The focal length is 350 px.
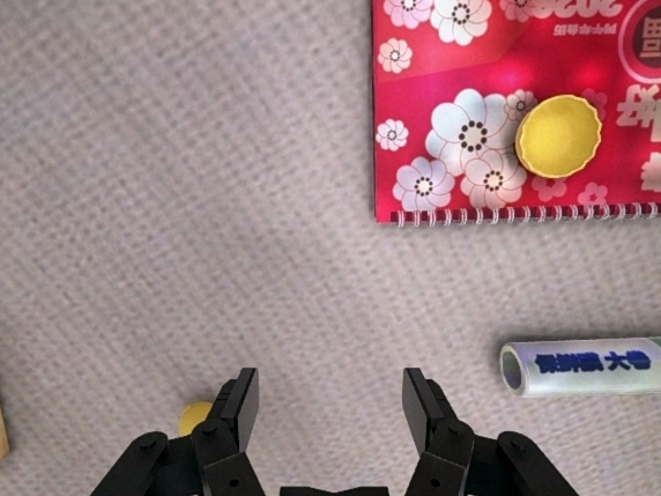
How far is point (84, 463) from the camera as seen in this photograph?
291 millimetres

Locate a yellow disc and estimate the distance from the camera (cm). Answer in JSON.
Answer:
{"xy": [571, 143], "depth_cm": 22.2}

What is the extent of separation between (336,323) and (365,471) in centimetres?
13.8

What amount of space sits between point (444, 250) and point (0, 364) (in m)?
0.358

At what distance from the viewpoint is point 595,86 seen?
8.62 inches

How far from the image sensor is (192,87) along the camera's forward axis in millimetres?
229

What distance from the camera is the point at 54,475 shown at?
29.4 cm

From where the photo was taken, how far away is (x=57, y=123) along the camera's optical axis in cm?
23.3

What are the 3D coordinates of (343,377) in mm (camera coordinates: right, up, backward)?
(10, -103, -276)

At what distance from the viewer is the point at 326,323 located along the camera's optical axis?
266 mm

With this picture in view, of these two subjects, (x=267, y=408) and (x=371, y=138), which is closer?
(x=371, y=138)

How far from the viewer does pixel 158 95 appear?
0.754 feet

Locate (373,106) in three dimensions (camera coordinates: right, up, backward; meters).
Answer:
(0.028, 0.092, -0.225)

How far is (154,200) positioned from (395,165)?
0.560 feet

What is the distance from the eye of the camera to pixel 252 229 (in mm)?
250

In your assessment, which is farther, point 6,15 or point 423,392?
point 6,15

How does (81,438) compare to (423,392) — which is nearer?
(423,392)

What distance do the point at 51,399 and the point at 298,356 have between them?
20.6 cm
